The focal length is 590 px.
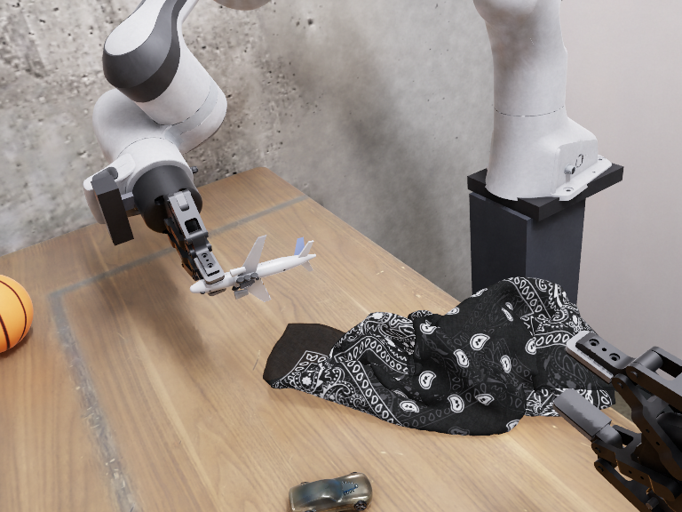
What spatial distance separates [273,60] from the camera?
1243 millimetres

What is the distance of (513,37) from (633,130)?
27.56 inches

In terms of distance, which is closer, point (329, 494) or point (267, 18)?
point (329, 494)

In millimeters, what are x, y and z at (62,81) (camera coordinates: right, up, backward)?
(-499, 313, -1064)

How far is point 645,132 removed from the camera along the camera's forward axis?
1.36 metres

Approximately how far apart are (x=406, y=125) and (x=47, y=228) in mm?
848

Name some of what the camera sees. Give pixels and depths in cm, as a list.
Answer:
- toy car (358, 493): 56.1 cm
- toy airplane (244, 276): 66.8 cm
- black bandana (520, 351): 62.4 cm

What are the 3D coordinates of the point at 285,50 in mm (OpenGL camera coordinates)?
(-117, 432, -1249)

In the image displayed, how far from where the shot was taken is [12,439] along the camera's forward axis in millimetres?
707

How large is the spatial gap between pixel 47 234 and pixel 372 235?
2.533ft

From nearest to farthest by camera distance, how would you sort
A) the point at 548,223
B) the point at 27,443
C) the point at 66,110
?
the point at 27,443 → the point at 548,223 → the point at 66,110

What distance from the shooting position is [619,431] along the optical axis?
431 mm

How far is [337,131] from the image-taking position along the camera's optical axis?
1.39m

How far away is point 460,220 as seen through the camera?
1709 millimetres

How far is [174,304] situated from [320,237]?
0.27m

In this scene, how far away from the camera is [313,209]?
1.11 m

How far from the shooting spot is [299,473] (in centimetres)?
60.8

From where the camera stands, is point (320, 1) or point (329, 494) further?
point (320, 1)
